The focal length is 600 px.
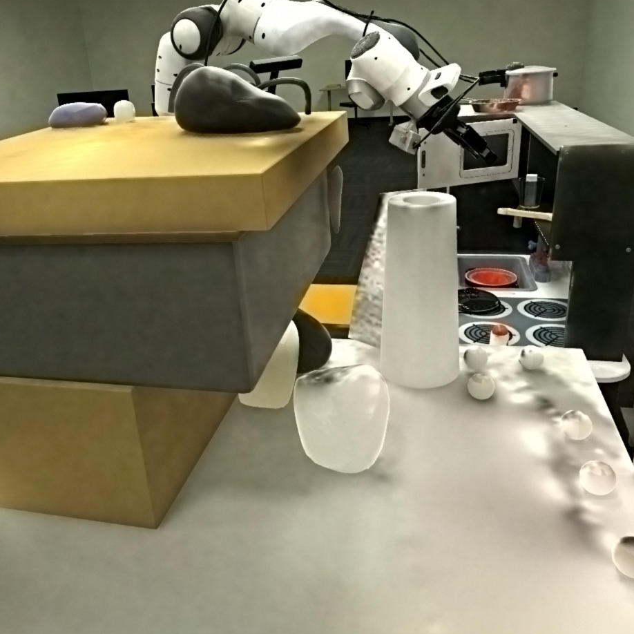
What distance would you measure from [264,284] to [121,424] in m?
0.15

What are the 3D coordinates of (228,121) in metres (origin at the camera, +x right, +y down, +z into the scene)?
(-0.073, -0.161, 0.486)

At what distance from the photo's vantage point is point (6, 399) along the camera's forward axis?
0.45m

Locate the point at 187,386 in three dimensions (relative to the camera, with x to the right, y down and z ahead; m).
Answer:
(-0.090, 0.048, 0.415)

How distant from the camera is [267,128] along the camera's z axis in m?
0.49

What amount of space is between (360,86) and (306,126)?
28.73 inches

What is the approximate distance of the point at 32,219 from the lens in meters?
0.38

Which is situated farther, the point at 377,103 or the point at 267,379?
the point at 377,103

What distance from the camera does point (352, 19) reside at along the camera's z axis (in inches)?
48.63

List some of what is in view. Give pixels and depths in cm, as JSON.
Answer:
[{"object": "yellow-tan rectangular slab", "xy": [197, 178], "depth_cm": 34.9}, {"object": "tall white cylinder", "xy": [406, 267], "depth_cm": 59.8}, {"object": "white rounded block", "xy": [360, 409], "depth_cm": 49.7}, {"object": "dark bag", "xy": [231, 108], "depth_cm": 47.8}, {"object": "dark grey box", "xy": [26, 298], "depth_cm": 40.9}]

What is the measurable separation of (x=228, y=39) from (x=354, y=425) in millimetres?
1087

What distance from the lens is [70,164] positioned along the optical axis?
1.352 ft

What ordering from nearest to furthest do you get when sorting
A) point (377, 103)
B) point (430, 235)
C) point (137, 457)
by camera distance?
point (137, 457)
point (430, 235)
point (377, 103)

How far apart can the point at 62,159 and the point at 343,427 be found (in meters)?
0.30

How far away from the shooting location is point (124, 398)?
0.42 metres

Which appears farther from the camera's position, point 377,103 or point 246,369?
point 377,103

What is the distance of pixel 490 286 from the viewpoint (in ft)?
4.89

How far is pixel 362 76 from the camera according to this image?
1176mm
